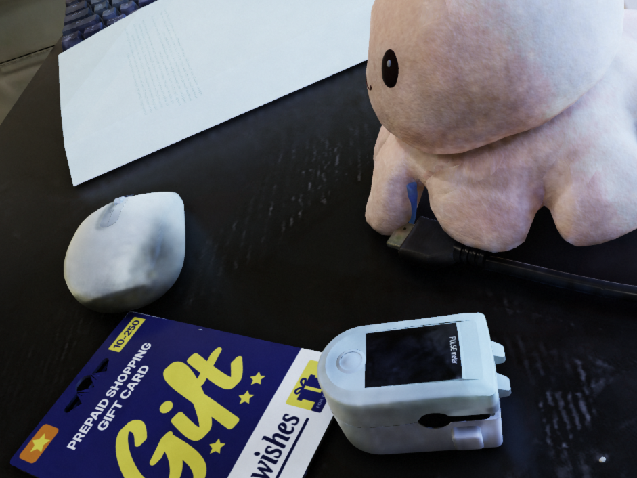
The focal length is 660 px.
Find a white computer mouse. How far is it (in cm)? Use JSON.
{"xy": [139, 241], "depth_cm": 33.9}
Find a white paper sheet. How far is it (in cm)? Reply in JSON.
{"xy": [144, 82], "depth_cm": 52.3}
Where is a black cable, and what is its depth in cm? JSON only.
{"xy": [415, 238], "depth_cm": 30.1}
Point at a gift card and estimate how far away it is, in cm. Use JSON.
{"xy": [166, 413], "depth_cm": 28.3}
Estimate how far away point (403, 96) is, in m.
0.26
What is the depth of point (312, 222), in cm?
35.5
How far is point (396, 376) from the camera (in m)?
0.22
